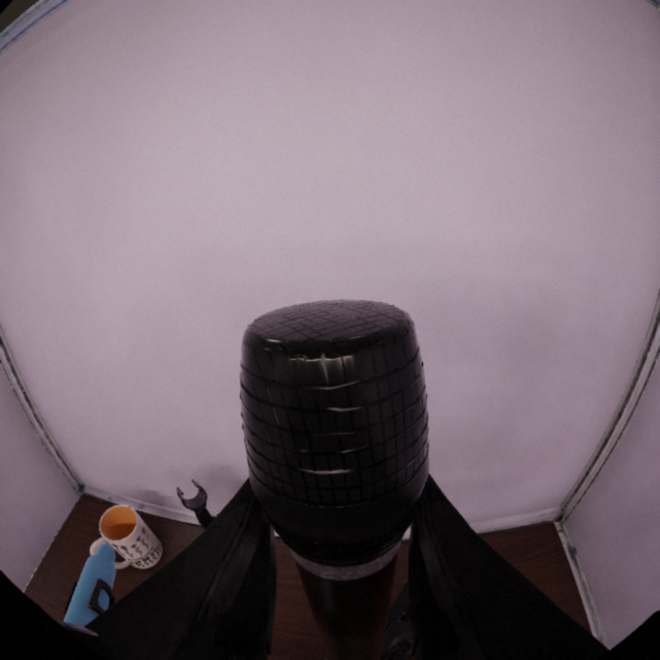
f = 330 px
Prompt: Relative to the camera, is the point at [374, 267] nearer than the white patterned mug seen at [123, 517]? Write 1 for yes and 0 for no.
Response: 1

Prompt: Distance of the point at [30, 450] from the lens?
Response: 505 mm.

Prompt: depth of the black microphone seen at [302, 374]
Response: 53 mm.

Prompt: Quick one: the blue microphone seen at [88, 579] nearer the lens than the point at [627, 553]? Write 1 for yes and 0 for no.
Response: 1

